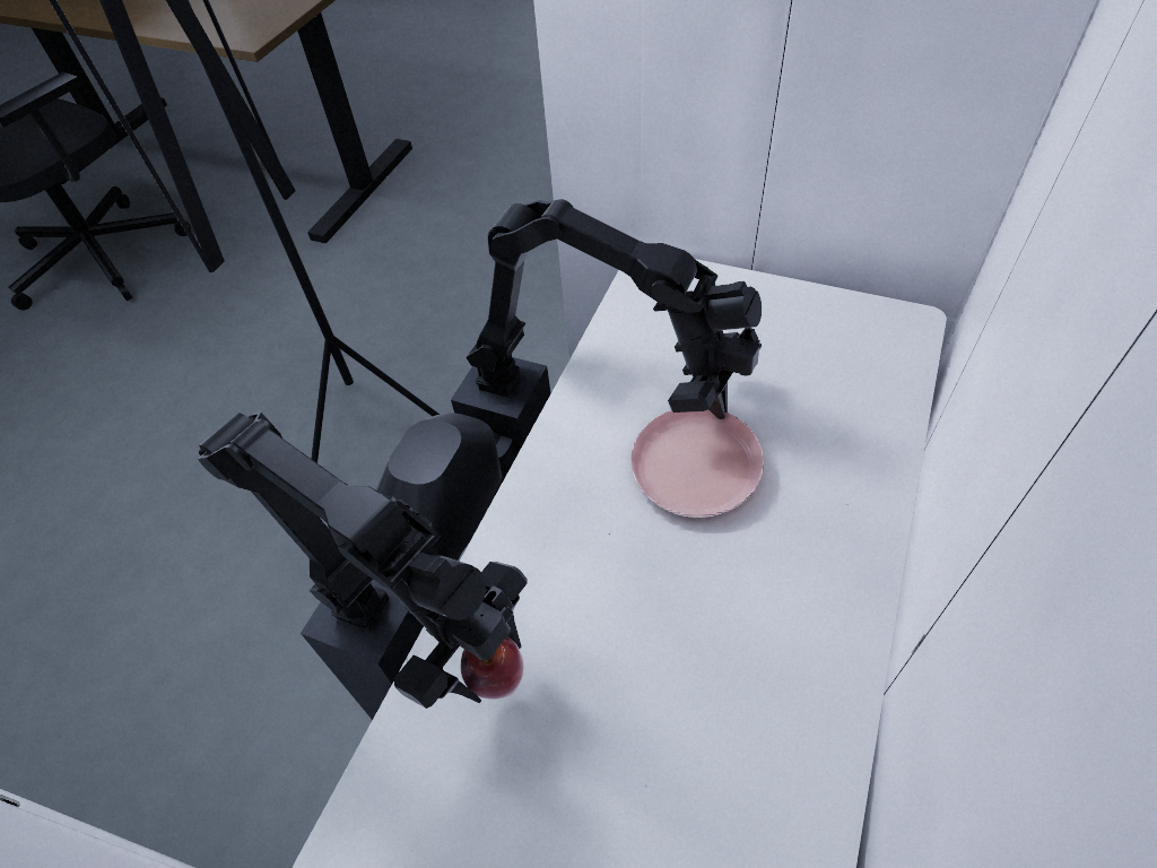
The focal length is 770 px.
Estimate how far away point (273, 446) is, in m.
0.86
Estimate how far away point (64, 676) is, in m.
1.86
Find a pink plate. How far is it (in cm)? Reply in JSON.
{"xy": [680, 456], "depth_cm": 120.9}
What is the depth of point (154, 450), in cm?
228.1
